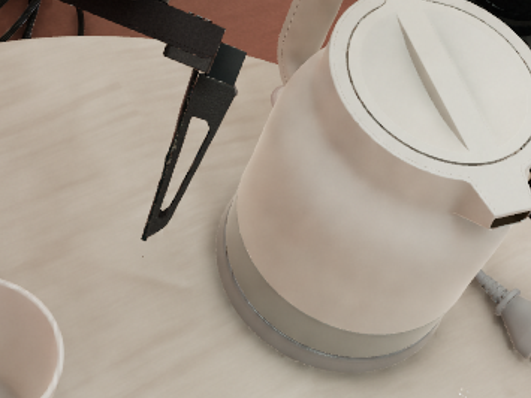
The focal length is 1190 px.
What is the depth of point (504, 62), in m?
0.599
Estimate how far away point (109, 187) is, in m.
0.690
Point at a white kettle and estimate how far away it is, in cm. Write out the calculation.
Pixel: (331, 225)
Edge pixels: (271, 113), (529, 187)
Size in the image = sqrt((529 - 271)^2 + (187 - 113)^2) = 268 px
Actual size ≈ 13.8 cm
Distance = focal length * actual size / size in the image = 1190 * 13.8 / 268 = 61.3 cm
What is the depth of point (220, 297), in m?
0.678
